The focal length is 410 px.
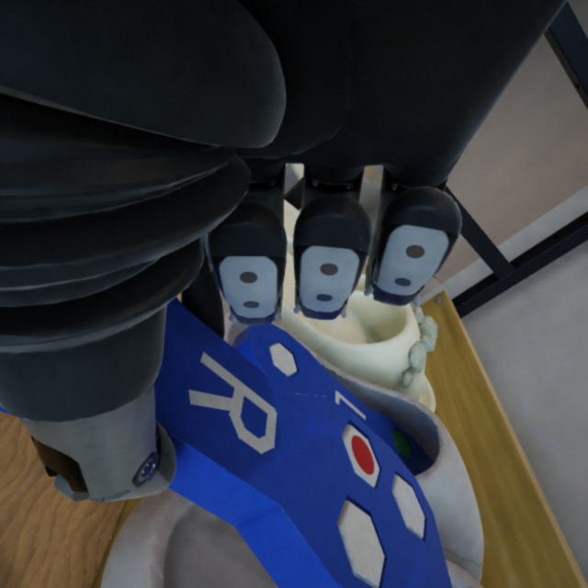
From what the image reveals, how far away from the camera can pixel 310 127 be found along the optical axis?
0.168 ft

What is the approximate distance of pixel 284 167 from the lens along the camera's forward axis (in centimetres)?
10.1

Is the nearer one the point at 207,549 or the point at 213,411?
the point at 213,411

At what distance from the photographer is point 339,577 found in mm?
108

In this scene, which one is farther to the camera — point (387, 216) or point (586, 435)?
point (586, 435)

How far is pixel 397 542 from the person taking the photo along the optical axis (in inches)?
5.54

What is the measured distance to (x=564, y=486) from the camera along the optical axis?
0.379 meters

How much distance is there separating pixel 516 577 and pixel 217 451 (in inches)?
13.18

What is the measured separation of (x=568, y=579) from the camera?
28.8cm

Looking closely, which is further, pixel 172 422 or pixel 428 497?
pixel 428 497

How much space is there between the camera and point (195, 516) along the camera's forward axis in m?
0.166

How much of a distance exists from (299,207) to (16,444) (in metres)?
0.373

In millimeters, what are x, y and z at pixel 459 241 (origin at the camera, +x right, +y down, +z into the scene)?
(775, -247, 1905)

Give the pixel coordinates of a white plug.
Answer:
[366,548]

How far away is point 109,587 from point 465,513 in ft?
0.671

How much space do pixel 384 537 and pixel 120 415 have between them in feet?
0.380

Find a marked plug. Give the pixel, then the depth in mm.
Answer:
(355,441), 157 mm

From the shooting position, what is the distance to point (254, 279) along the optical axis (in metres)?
0.073

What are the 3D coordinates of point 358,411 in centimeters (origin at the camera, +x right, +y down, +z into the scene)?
(4.5, 8.1, 28.1)
